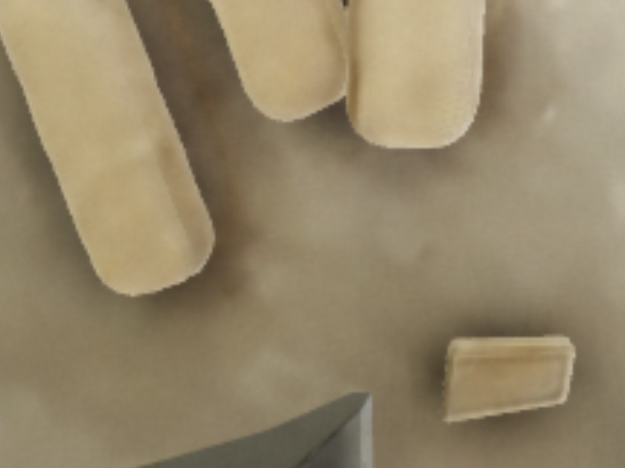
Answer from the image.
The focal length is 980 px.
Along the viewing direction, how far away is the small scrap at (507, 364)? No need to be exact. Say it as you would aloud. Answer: six inches
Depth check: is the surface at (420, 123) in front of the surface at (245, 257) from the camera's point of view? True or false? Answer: true
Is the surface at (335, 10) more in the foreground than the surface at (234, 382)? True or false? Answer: true
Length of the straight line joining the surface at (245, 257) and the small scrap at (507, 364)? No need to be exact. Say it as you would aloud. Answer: two inches
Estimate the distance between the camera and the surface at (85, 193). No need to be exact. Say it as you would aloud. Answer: six inches
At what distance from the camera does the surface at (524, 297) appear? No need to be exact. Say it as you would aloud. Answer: six inches
